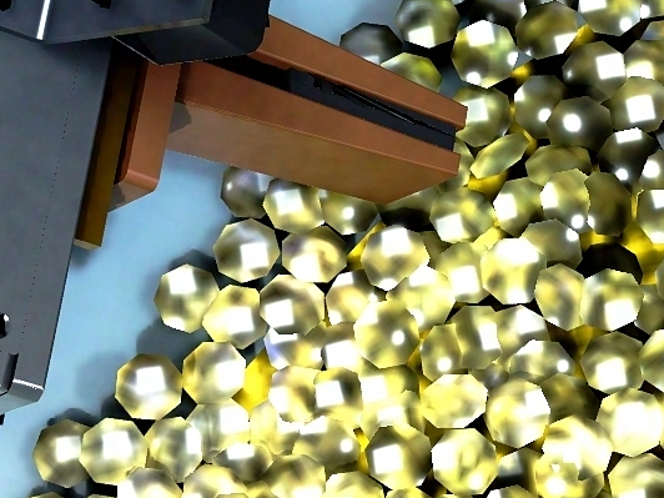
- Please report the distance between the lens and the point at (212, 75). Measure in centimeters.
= 48.9
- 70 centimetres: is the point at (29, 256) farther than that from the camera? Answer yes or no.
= No
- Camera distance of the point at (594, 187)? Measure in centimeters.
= 52.5
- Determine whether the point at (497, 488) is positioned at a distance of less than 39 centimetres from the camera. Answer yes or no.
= No
